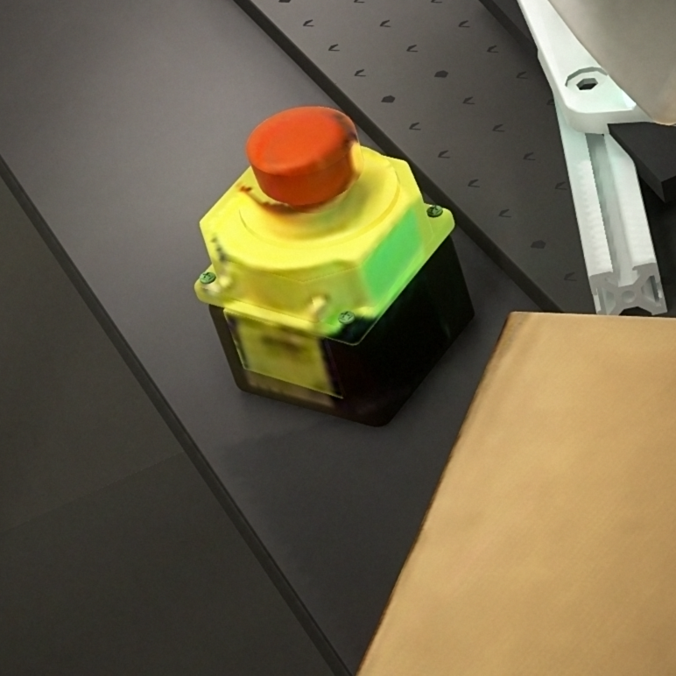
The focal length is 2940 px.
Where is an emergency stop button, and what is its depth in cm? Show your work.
Position in the image: (354, 228)
Endpoints: (236, 384), (408, 166)
Size in the image = sqrt((408 - 236)^2 + (384 - 166)^2) = 278 px
Real size: about 10.8 cm
Depth = focal length * real size / size in the image = 2940 * 10.8 / 278 = 114.2 cm
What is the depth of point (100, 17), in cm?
137.6
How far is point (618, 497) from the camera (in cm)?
70.7
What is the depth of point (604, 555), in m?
0.693
